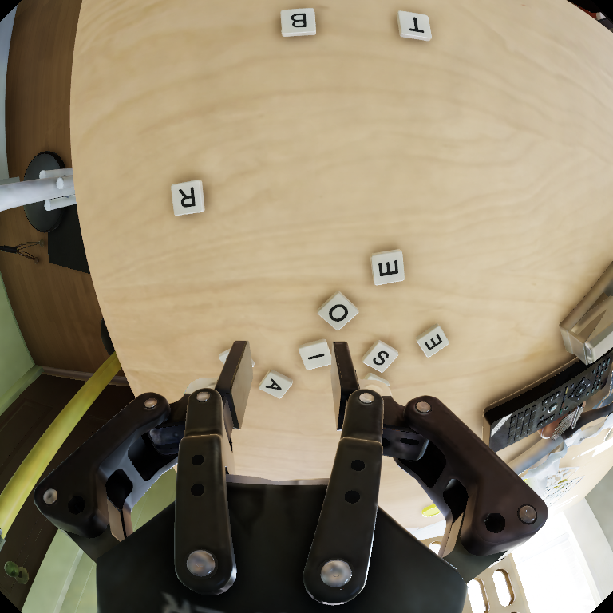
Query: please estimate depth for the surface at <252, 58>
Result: 11.5 centimeters
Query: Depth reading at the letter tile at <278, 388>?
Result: 19.7 centimeters
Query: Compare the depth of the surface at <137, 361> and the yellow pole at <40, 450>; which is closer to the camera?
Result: the surface at <137, 361>
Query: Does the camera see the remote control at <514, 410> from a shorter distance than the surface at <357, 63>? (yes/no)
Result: no
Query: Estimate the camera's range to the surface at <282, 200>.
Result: 15.0 centimeters
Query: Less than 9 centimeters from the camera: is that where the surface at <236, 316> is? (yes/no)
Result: no
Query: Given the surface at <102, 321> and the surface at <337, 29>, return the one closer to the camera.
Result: the surface at <337, 29>
